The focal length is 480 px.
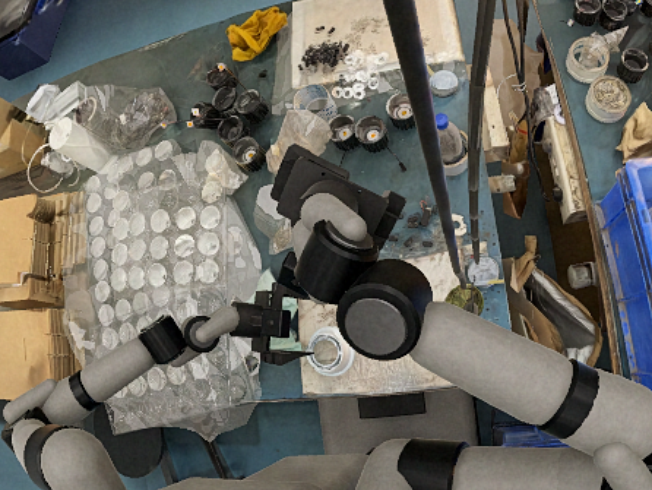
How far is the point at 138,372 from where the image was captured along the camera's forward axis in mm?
690

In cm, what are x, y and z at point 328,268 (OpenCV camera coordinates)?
(0.2, 1.8, 36.9)

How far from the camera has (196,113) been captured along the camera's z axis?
969 millimetres

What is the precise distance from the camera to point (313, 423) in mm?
1616

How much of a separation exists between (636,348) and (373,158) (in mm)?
630

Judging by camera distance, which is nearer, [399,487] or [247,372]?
[399,487]

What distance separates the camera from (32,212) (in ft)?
3.44

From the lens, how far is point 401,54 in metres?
0.10

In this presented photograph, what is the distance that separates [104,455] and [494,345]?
0.43 meters

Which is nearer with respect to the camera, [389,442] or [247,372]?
[389,442]

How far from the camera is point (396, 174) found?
0.94 m

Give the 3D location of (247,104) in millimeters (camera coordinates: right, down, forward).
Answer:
(-185, -315, 1062)

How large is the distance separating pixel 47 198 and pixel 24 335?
0.38 meters

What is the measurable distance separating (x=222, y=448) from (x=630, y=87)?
68.88 inches

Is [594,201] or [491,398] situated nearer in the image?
[491,398]

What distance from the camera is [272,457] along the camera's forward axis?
64.41 inches

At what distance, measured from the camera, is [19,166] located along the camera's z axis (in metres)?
1.29
